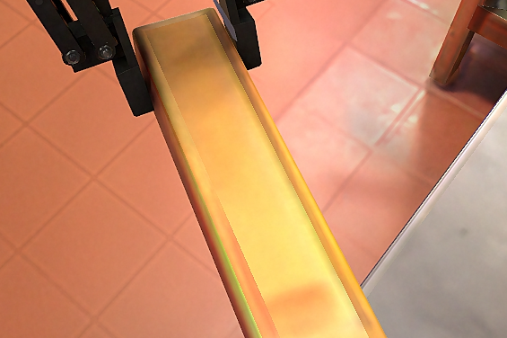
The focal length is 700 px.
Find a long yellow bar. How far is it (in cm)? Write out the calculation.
Position in the image: (274, 226)
Edges: (201, 228), (302, 175)
Apparent span = √((302 - 201)² + (228 - 175)²) = 114 px
True span ≈ 3.3 cm
Distance from the camera = focal length × true span / apparent span = 700 × 3.3 / 114 = 20.3 cm
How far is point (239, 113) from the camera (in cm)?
21.5
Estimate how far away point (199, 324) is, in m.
0.908
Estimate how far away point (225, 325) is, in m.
0.906
